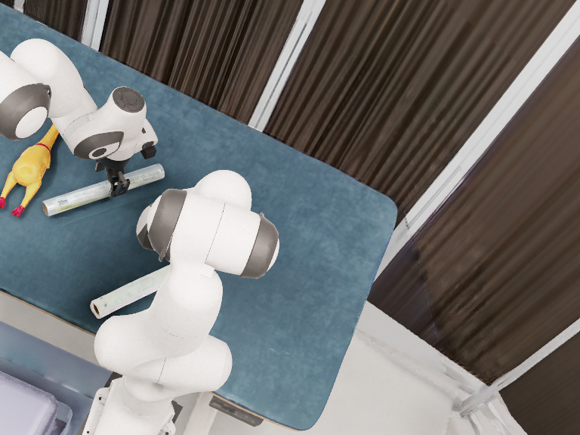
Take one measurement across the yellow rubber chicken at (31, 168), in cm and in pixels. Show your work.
True size ≈ 6.6 cm
Edge pixels: (17, 160), (42, 175)
Size in pixels = √((42 − 17)² + (175 − 160)²) = 29 px
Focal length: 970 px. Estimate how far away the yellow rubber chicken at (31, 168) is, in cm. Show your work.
Depth = focal length × true size / size in pixels = 970 × 6.6 / 29 = 220.8 cm
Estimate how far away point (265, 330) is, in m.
2.284
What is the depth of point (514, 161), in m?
2.288
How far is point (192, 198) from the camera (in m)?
1.568
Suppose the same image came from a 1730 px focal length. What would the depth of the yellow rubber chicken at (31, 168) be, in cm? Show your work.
Depth = focal length × true size / size in pixels = 1730 × 6.6 / 29 = 393.7 cm
